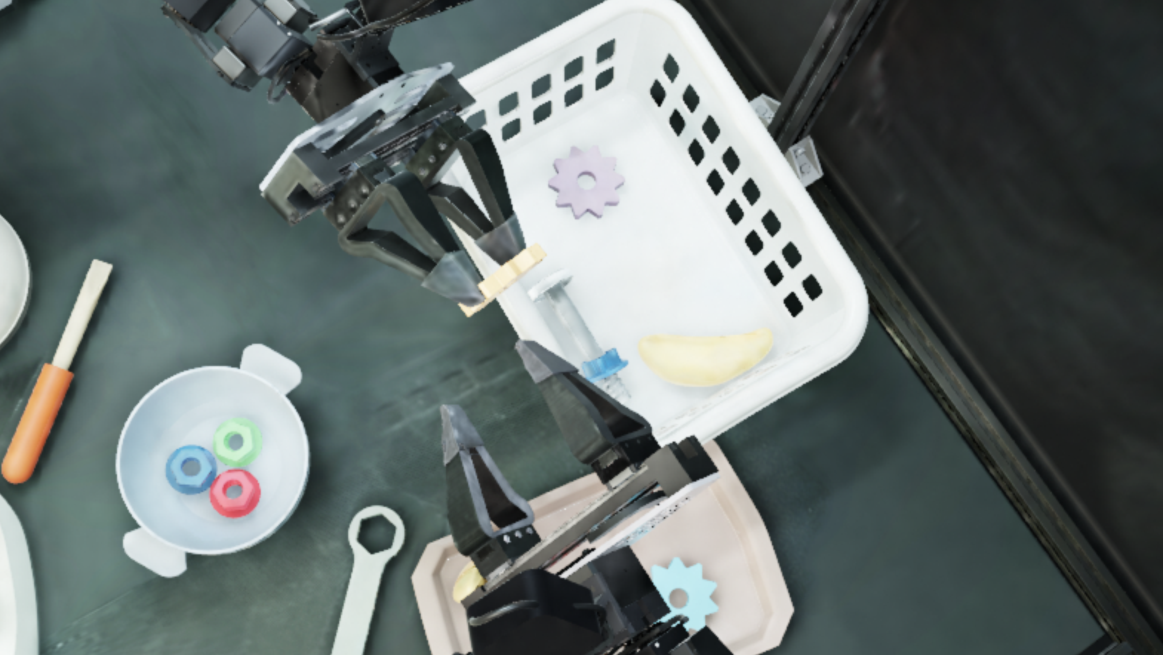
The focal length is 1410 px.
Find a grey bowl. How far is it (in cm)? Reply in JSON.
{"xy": [280, 473], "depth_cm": 94.1}
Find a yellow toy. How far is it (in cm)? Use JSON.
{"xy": [664, 362], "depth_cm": 94.7}
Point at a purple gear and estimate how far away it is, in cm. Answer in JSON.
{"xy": [594, 159], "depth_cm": 99.0}
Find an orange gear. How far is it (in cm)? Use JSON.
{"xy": [500, 285], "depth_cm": 73.2}
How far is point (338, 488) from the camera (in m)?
0.945
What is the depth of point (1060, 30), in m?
0.657
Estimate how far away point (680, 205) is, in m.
0.997
